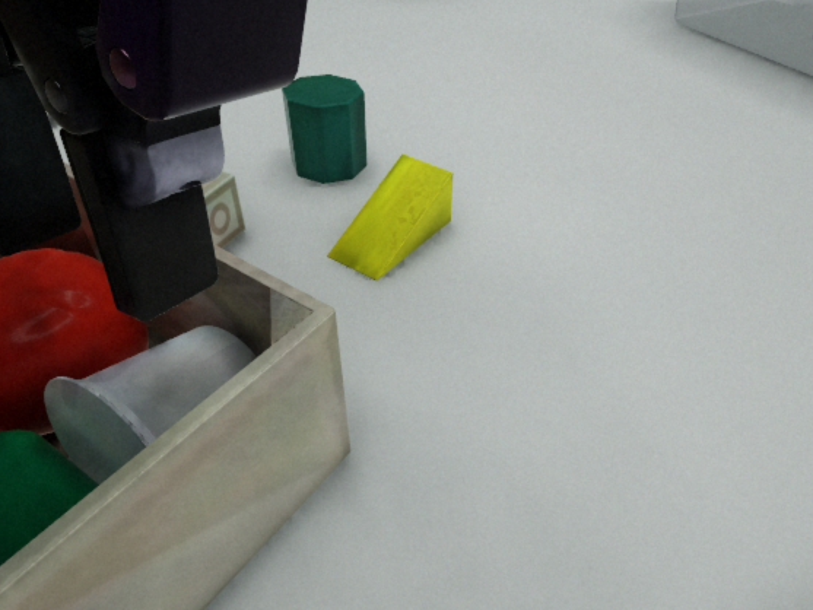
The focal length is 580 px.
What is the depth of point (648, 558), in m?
0.168
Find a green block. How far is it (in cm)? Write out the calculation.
Location: (329, 124)
Opposite edges: (320, 74), (335, 182)
Apparent span = sqrt((335 - 320)**2 + (182 - 74)**2) = 109 px
True span ~ 5.5 cm
Distance = focal length * true span / apparent span = 580 * 5.5 / 109 = 29.3 cm
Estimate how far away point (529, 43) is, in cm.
45.9
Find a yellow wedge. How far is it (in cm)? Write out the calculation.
Location: (384, 232)
Opposite edges: (362, 274), (440, 167)
Apparent span = sqrt((440 - 362)**2 + (274 - 167)**2) = 132 px
True span ~ 6.2 cm
Distance = focal length * true span / apparent span = 580 * 6.2 / 132 = 27.2 cm
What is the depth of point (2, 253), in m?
0.136
